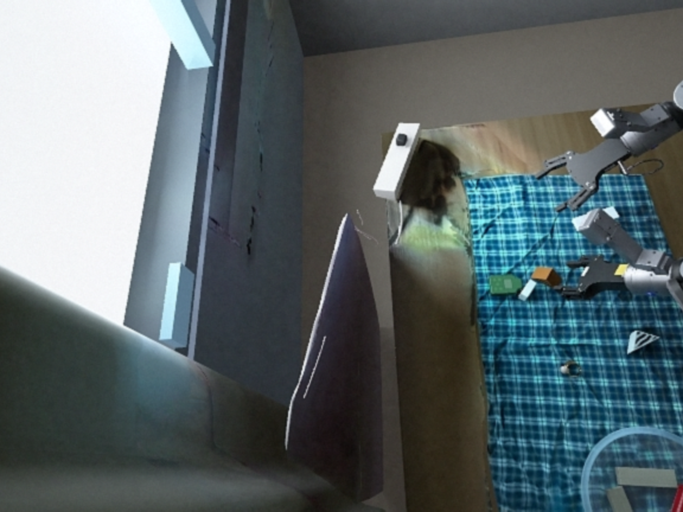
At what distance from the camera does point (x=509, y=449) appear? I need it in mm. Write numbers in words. Eight hundred fifty-two millimetres
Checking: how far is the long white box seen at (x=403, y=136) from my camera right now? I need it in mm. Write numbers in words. One thousand one hundred two millimetres
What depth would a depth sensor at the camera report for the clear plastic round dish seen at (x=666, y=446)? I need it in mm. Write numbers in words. Eight hundred two millimetres
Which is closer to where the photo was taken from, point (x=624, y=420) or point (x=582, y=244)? Point (x=624, y=420)
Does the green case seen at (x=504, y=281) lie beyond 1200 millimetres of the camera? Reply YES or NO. NO
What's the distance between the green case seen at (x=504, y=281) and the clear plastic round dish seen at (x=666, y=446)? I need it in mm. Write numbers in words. Three hundred eighty-seven millimetres
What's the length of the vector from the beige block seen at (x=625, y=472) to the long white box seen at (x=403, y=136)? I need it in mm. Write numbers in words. Seven hundred eighty-eight millimetres
